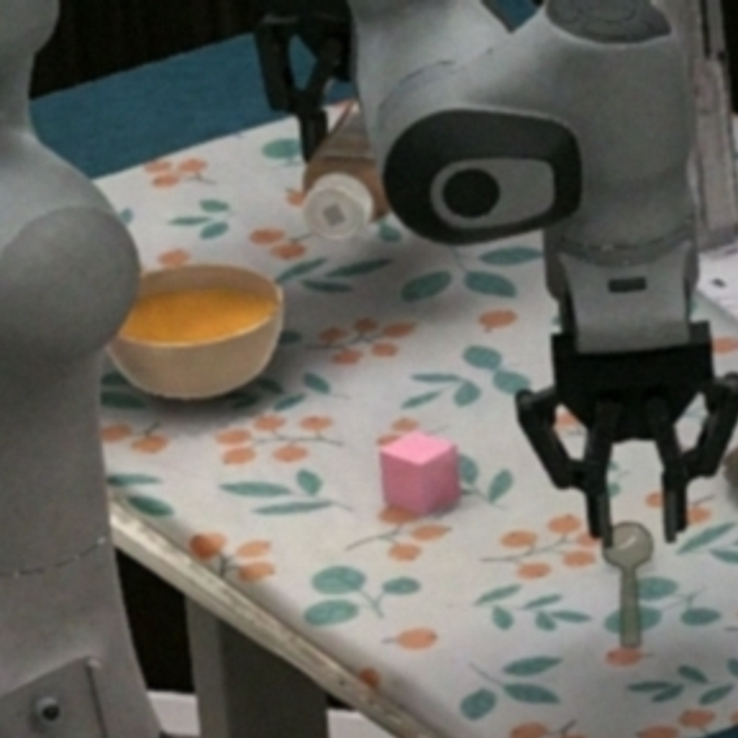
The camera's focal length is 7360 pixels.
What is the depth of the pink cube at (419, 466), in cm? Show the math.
Physical size ≈ 5.6 cm
Opposite edges: (416, 430), (424, 517)
Apparent size = √((424 - 416)² + (517 - 430)²) = 87 px
Depth = focal length · physical size / apparent size = 7360 · 5.6 / 87 = 473.7 cm
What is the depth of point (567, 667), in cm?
426.8
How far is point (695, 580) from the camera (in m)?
4.350
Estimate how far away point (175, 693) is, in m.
5.681
